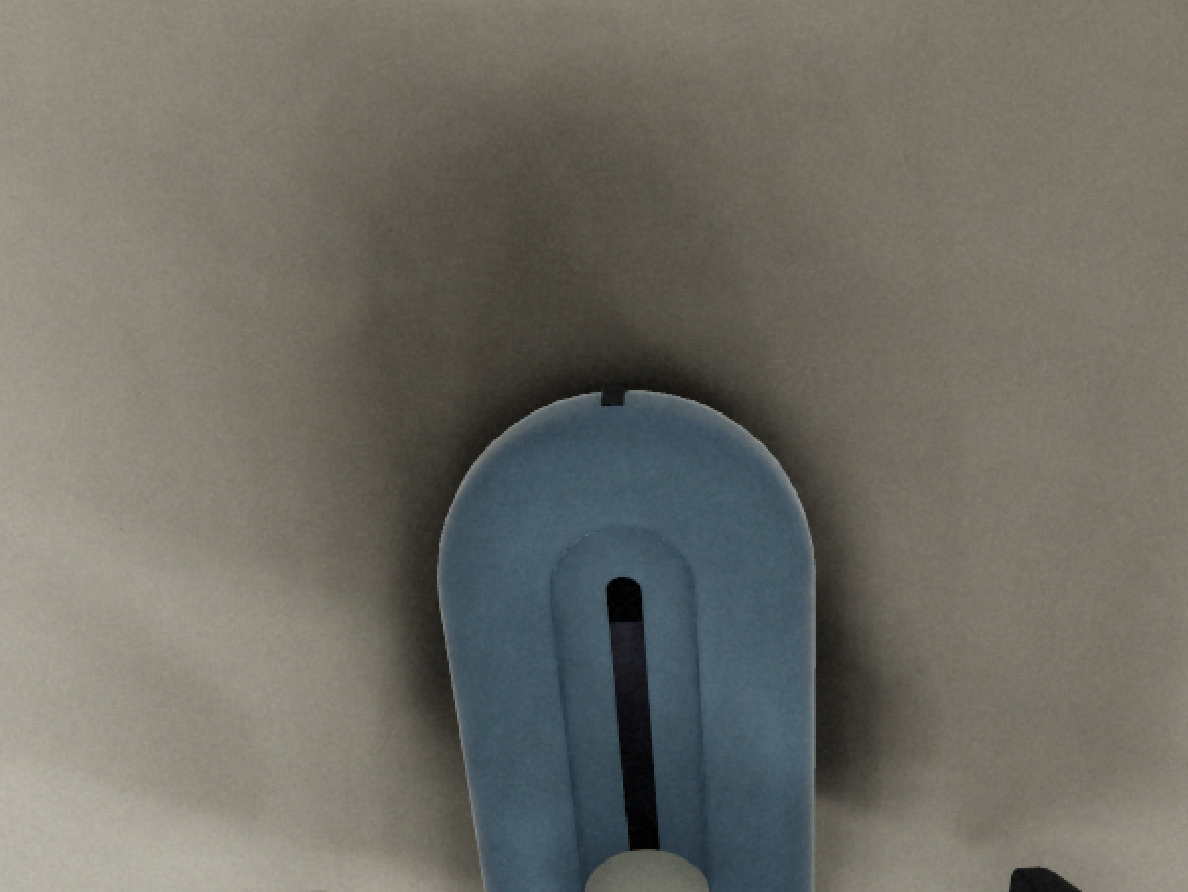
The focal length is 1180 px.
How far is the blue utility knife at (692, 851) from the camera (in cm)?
10.2
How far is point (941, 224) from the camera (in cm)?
9.2
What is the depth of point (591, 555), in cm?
9.0
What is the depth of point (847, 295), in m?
0.09
